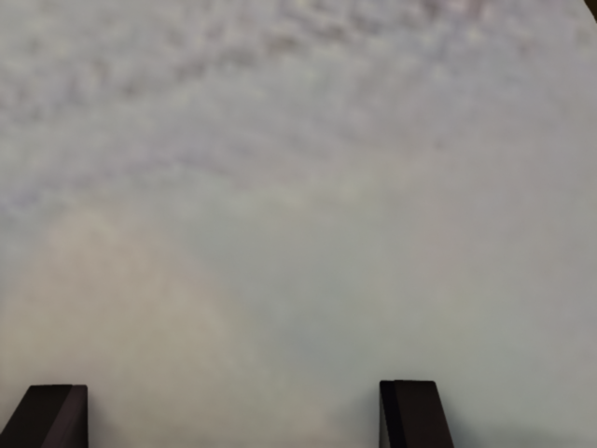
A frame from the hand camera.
Q: Less than 9 centimeters from the camera: is that where point (104, 293) is?
A: Yes
Q: How far is point (587, 432) from me, looking through this camera?
A: 6 centimeters
Q: Say the depth of point (222, 324).
A: 6 centimeters
Q: What's the distance to point (95, 218) from the camera position?
A: 6 centimeters
Q: What's the depth of point (211, 372) in this frame?
A: 6 centimeters
Q: Is point (333, 220) nearer than 9 centimeters to the camera or not?
A: Yes
